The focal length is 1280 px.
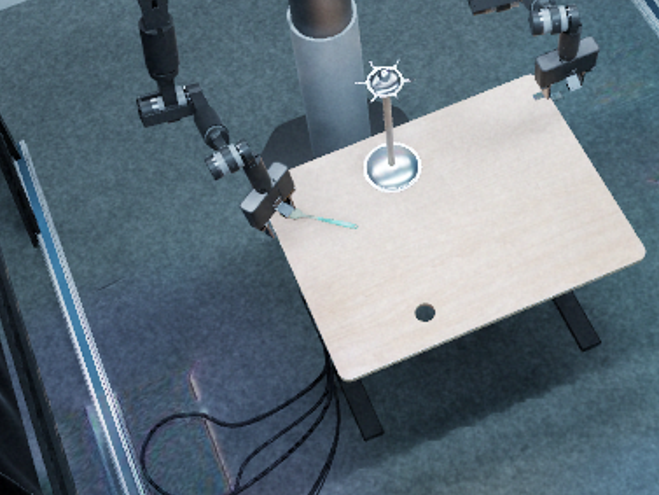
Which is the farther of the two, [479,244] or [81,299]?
[81,299]

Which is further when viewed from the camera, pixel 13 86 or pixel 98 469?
pixel 13 86

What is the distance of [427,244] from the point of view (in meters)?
3.17

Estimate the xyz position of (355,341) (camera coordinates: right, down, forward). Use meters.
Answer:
(0.062, 0.224, 3.066)

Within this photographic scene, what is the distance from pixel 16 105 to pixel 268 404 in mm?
1402

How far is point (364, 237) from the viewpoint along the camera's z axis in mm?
3196

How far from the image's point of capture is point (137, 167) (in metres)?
4.09

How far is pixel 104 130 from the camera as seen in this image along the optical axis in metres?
4.17

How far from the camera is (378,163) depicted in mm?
3271

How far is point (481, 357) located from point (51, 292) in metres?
1.31

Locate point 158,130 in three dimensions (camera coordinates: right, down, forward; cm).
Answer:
(-55.8, -38.1, 414.6)

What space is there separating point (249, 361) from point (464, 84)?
3.768 feet

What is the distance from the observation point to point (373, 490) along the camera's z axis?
351.5cm

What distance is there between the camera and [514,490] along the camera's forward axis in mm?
3481

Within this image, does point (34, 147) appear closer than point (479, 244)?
No

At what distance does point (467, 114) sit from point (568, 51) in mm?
481

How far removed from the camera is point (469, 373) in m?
3.65
